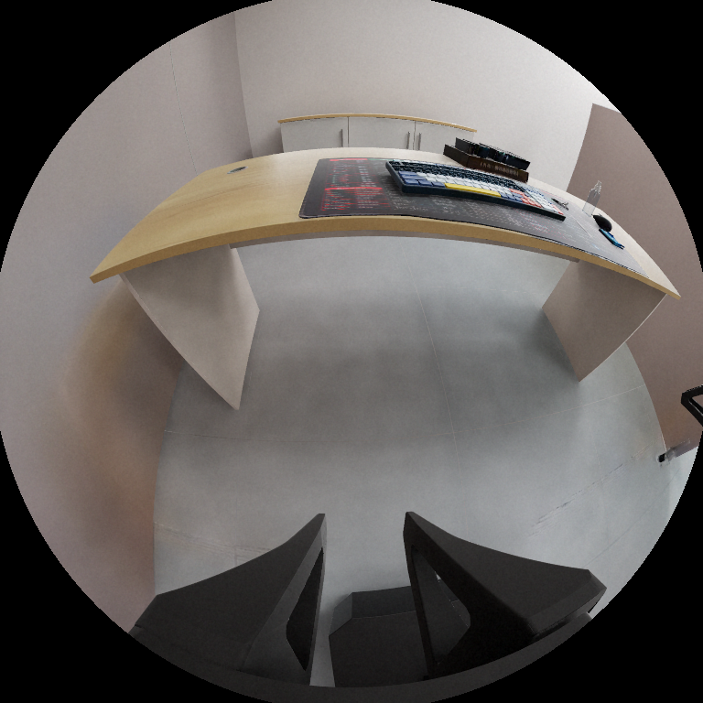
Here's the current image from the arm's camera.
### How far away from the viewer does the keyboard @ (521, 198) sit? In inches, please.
That's 13.4 in.

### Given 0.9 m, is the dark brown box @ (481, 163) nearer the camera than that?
yes

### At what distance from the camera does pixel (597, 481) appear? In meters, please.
Close to 0.638 m.

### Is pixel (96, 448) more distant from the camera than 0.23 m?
yes

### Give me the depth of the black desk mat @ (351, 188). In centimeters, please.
About 34.9 cm.

